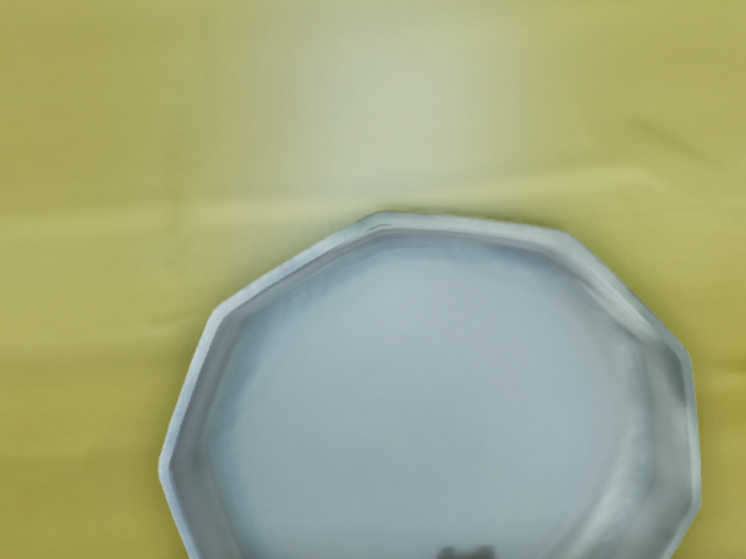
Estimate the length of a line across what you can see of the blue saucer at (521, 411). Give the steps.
Physical span ≈ 10.9 cm
Edges: (162, 447), (699, 447)
Apparent span = 699 - 162 = 537 px
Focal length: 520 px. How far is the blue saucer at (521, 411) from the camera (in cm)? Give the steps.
Depth = focal length × physical span / apparent span = 520 × 10.9 / 537 = 10.6 cm
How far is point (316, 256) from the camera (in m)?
0.09
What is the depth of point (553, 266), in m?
0.11
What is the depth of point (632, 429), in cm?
12.0
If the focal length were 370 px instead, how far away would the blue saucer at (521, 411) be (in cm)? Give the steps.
Depth = focal length × physical span / apparent span = 370 × 10.9 / 537 = 7.5 cm
